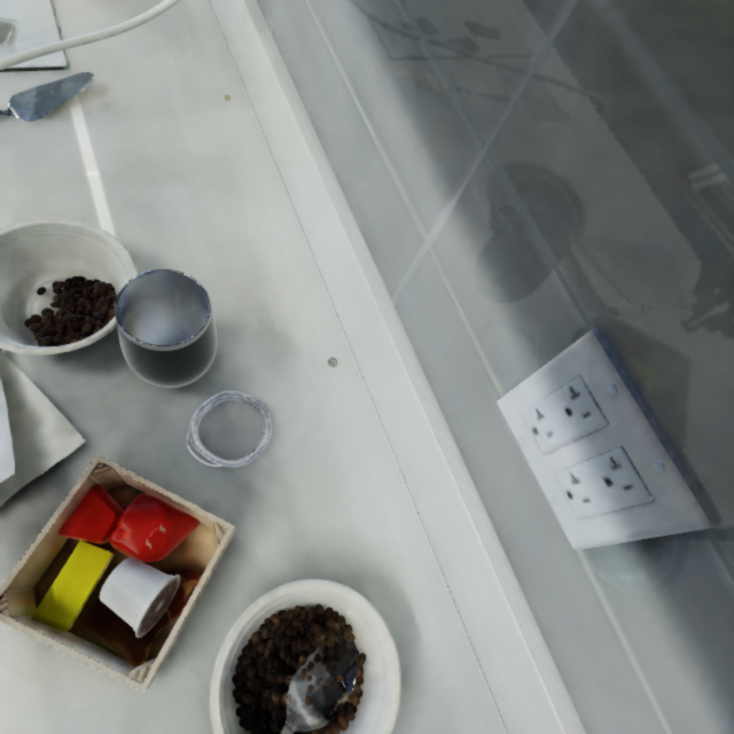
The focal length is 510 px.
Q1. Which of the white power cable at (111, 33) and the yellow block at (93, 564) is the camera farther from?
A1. The white power cable.

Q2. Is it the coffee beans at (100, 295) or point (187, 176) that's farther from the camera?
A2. Point (187, 176).

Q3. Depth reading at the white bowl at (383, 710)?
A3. 0.423 m.

